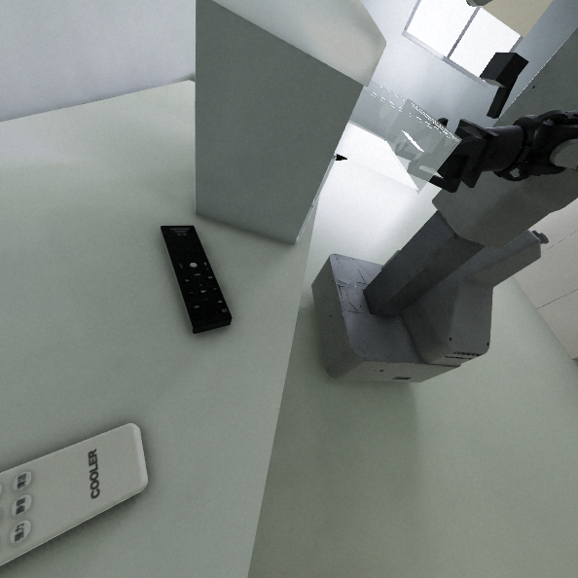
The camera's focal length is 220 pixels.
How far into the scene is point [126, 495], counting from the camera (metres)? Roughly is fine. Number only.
0.13
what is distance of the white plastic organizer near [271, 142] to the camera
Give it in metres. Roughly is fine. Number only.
0.27
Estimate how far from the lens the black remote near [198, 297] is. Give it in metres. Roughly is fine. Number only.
0.24
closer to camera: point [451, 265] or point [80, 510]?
point [80, 510]
